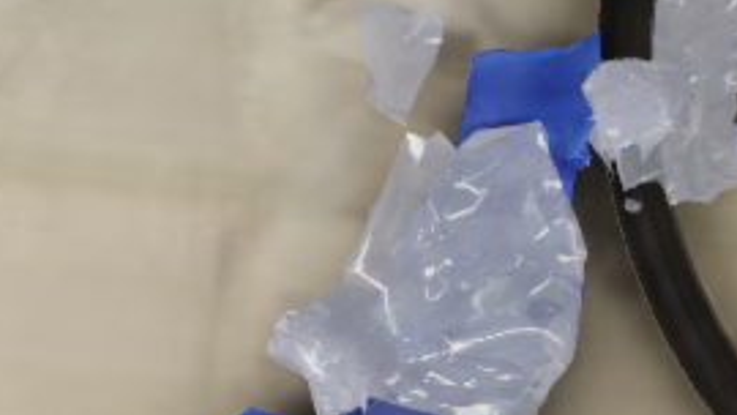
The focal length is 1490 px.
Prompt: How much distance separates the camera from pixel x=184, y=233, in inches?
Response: 6.3 in

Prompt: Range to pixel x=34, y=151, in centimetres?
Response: 16.0 cm

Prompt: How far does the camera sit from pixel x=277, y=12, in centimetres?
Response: 16.1 cm

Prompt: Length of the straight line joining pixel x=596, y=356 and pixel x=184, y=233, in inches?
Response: 1.8 in

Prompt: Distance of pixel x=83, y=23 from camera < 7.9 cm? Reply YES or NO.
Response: NO

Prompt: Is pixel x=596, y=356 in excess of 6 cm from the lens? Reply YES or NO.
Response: YES

